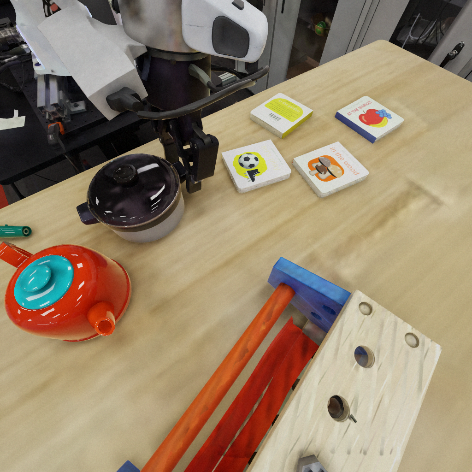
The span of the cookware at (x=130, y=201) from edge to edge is 12.5cm.
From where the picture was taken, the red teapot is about 23.6cm away.
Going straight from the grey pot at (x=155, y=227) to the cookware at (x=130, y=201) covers 4.7cm.
